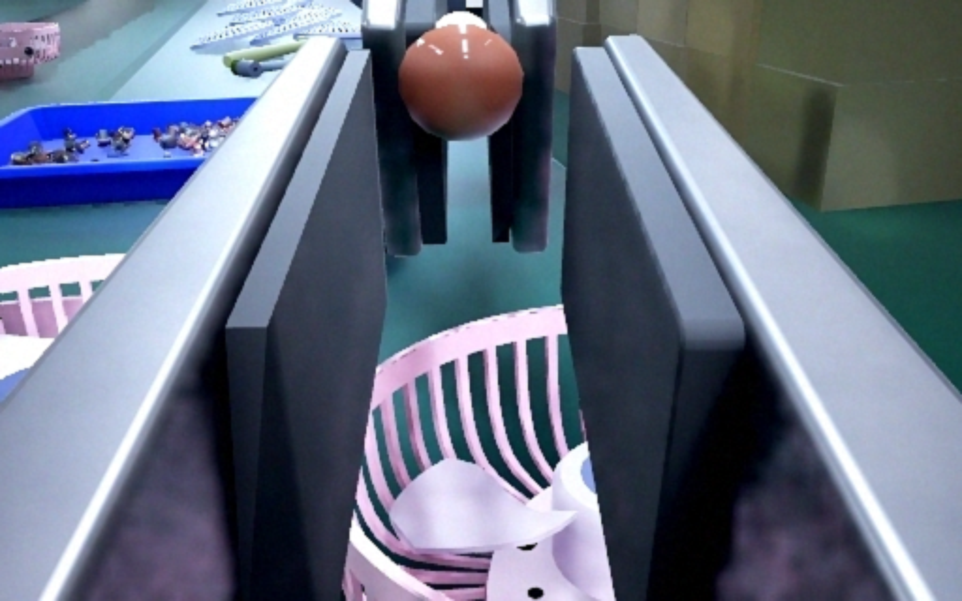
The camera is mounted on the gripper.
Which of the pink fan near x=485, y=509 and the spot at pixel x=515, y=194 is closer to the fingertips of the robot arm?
the spot at pixel x=515, y=194
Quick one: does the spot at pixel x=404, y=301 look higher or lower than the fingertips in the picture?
lower
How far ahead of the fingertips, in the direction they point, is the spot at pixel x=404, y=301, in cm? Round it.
32 cm
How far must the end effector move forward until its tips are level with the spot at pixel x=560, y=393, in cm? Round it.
21 cm
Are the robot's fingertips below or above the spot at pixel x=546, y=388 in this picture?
above
